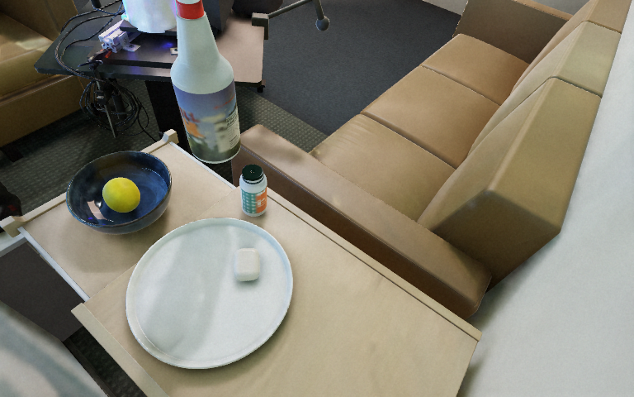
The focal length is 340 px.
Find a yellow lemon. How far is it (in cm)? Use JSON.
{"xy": [128, 195], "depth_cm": 64.4}
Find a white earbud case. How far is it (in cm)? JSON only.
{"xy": [245, 270], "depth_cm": 56.9}
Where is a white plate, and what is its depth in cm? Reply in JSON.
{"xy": [204, 315], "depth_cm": 53.5}
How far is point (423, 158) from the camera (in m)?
1.285
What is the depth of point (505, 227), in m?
0.641
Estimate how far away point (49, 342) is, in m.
0.902
